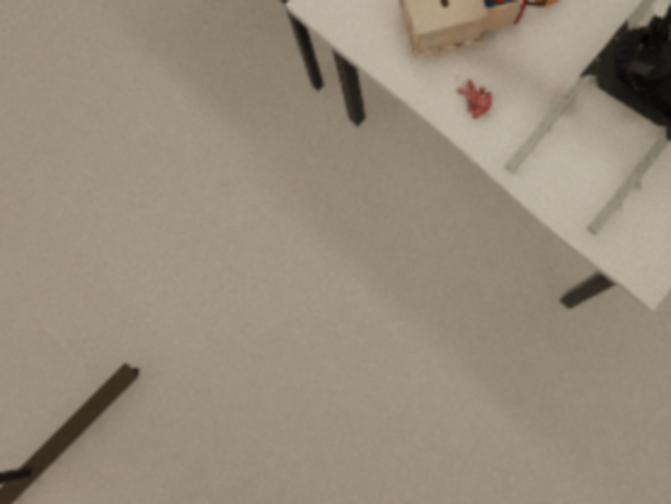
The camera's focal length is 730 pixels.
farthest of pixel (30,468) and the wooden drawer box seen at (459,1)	Pixel (30,468)
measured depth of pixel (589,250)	1.5 meters
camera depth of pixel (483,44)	1.6 meters
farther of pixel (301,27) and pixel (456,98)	Pixel (301,27)
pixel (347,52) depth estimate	1.6 meters
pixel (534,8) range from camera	1.6 meters
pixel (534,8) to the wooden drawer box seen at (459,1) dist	0.2 meters
